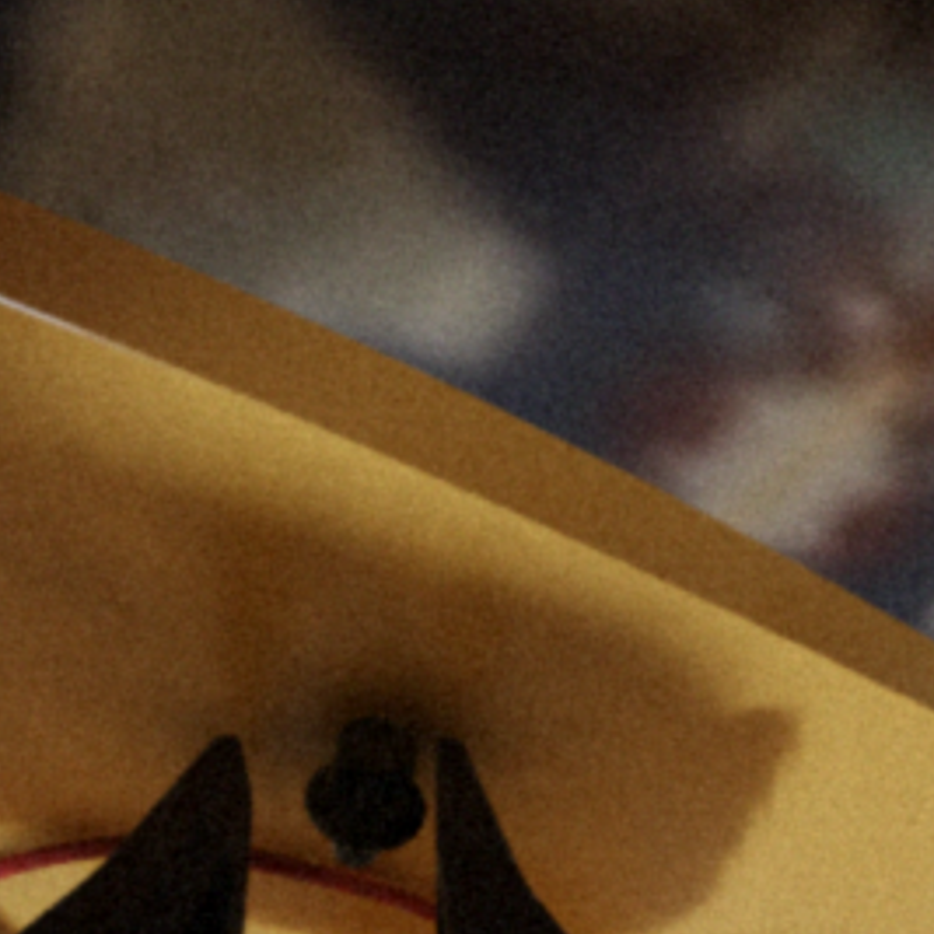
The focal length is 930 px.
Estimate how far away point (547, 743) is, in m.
0.121
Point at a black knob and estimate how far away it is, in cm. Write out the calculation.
Position in the image: (358, 823)
Edge pixels: (324, 835), (417, 742)
Apparent size = √((417 - 324)² + (835 - 742)²) = 132 px
True size ≈ 1.7 cm
Depth = focal length × true size / apparent size = 930 × 1.7 / 132 = 12.0 cm
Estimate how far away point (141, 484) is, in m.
0.087
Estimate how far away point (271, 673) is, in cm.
11.1
